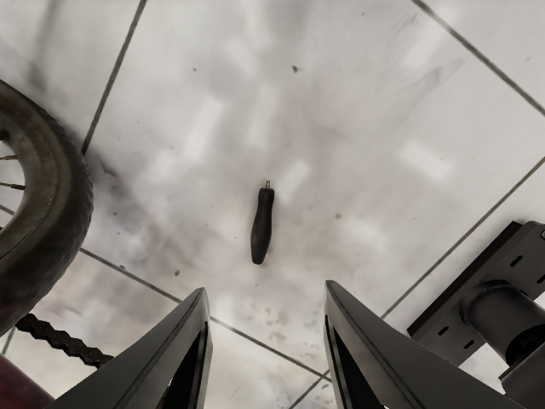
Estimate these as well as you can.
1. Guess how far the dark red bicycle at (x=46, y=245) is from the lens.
about 15.6 cm
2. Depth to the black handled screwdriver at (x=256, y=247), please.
about 27.3 cm
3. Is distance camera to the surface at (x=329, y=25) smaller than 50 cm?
yes
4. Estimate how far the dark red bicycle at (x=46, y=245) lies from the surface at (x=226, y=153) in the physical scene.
about 16.2 cm
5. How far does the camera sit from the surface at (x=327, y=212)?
about 28.2 cm
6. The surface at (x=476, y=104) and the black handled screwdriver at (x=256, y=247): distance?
about 25.9 cm
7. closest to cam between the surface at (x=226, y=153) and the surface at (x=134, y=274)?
the surface at (x=226, y=153)
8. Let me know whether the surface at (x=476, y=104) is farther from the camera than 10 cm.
yes
